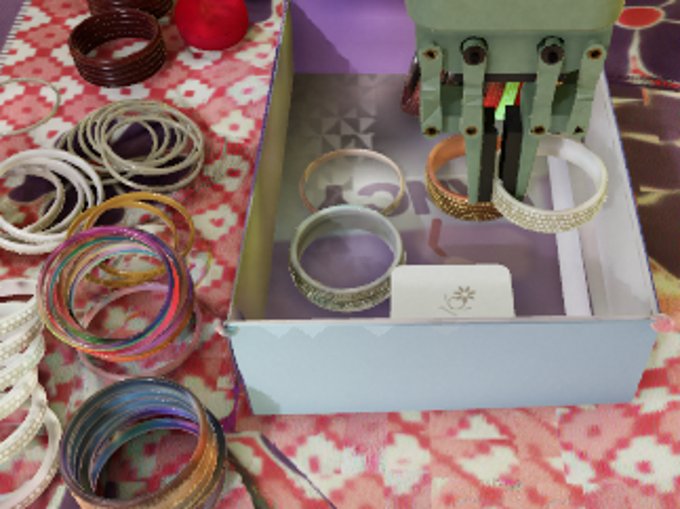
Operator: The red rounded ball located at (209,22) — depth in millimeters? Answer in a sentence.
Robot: From where the picture was taken, the red rounded ball located at (209,22) is about 646 millimetres away.
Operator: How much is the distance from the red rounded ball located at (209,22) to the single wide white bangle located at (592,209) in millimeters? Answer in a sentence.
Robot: In the real scene, the red rounded ball located at (209,22) and the single wide white bangle located at (592,209) are separated by 329 millimetres, point to point.
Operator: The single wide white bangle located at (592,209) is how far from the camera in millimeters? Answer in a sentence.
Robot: The range from the camera to the single wide white bangle located at (592,209) is 453 millimetres.
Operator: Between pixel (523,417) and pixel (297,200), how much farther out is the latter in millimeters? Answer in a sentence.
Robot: Pixel (297,200) sits deeper in the scene than pixel (523,417), by 109 millimetres.
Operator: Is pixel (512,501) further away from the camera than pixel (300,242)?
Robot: No.
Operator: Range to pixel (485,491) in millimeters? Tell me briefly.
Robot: The camera sees pixel (485,491) at a depth of 424 millimetres.
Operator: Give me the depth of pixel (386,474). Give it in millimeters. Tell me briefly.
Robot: Pixel (386,474) appears at a camera distance of 433 millimetres.
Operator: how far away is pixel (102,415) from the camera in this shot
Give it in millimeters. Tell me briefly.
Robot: The z-distance from the camera to pixel (102,415) is 432 millimetres.
